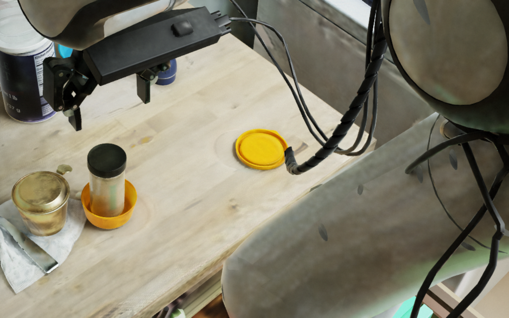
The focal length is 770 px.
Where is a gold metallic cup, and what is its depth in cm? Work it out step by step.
Position in the image: (37, 202)
Edge pixels: (30, 173), (60, 230)
Size in the image = sqrt((60 - 30)^2 + (230 - 173)^2) = 64 px
Physical size ≈ 8.5 cm
Distance from the camera = focal length * physical size / size in the image = 770 * 8.5 / 64 = 102.3 cm
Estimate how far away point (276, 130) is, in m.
1.211
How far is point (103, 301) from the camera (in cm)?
97.5
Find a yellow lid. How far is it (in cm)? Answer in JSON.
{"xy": [269, 150], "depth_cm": 117.0}
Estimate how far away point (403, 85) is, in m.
1.411
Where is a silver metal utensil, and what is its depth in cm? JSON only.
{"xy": [35, 254], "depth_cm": 100.0}
